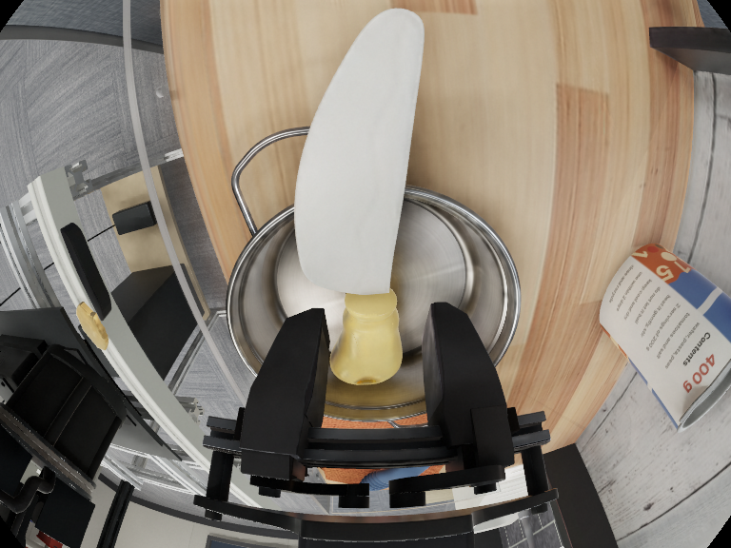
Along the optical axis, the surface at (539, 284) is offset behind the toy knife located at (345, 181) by 2.3 inches.
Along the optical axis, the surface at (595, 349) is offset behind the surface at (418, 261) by 1.4 inches.
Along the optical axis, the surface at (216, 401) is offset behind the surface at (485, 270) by 39.1 inches.
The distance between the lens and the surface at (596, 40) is 2.7 inches.
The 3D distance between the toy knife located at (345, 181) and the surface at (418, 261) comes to 2.2 inches.
